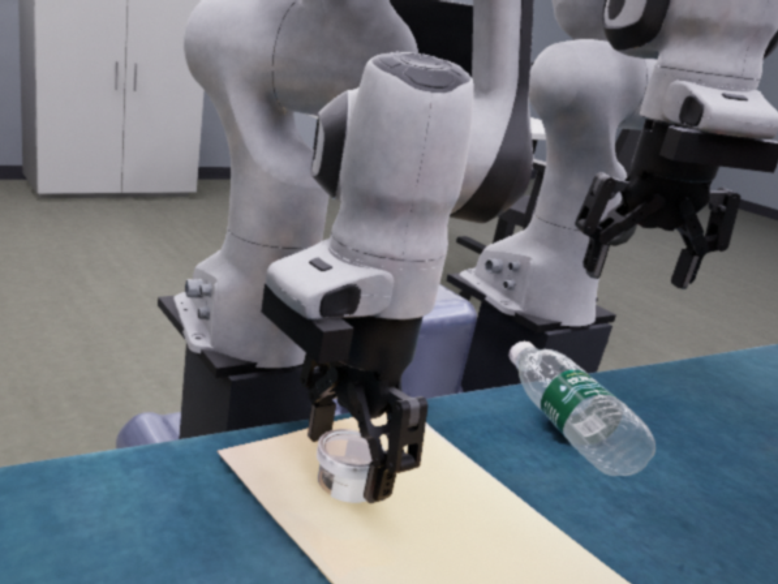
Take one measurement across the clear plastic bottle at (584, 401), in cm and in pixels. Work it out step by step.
Physical size ≈ 6.5 cm
Opposite edges: (559, 430), (600, 384)
Apparent size = √((600 - 559)² + (430 - 384)²) = 62 px
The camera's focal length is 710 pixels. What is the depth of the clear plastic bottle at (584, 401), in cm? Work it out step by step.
Distance = focal length · physical size / apparent size = 710 · 6.5 / 62 = 74.4 cm
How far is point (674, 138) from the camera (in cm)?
61.4
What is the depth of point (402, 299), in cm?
51.1
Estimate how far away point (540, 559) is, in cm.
56.6
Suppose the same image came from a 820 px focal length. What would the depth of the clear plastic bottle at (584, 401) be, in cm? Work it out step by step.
Distance = focal length · physical size / apparent size = 820 · 6.5 / 62 = 86.0 cm
